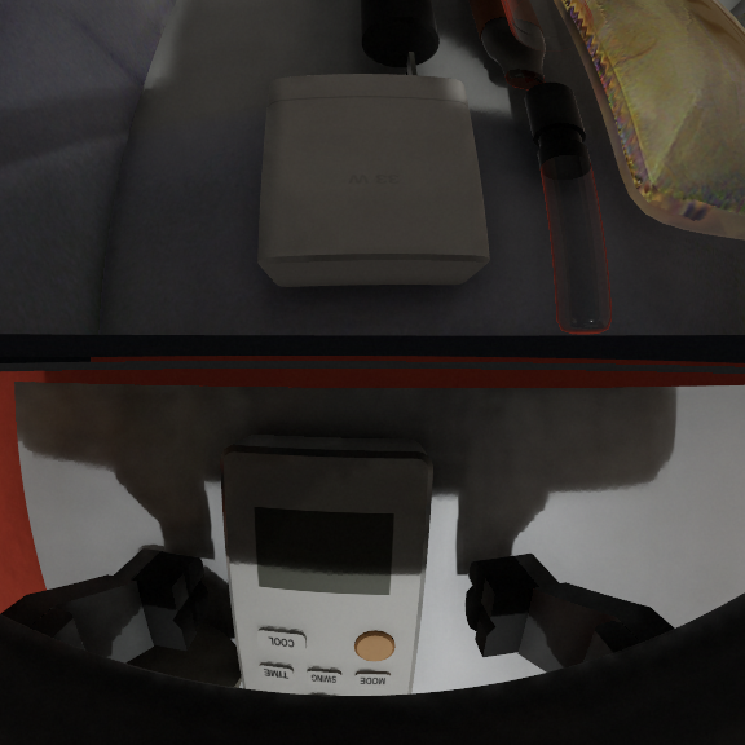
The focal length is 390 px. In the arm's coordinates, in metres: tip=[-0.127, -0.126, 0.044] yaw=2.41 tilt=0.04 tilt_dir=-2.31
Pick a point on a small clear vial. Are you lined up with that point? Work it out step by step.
Small clear vial: pixel (559, 113)
Going straight down, the gripper lands at: (336, 572)
Error right in the picture ≈ 0.069 m
Error up in the picture ≈ 0.133 m
Picture right, in the arm's axes = (cos(yaw), sin(yaw)) = (cos(2.41), sin(2.41)) = (-0.744, 0.668)
Picture up, in the arm's axes = (-sin(yaw), cos(yaw)) = (-0.668, -0.744)
Move = error right × picture right + error up × picture up = 0.069 × (-0.744, 0.668) + 0.133 × (-0.668, -0.744) = (-0.140, -0.053) m
New position = tip + move = (-0.127, -0.126) + (-0.140, -0.053) = (-0.267, -0.179) m
Distance to move = √((-0.140)² + (-0.053)²) = 0.150 m
Lined up (within 0.02 m)? 0.150 ≥ 0.02, so no
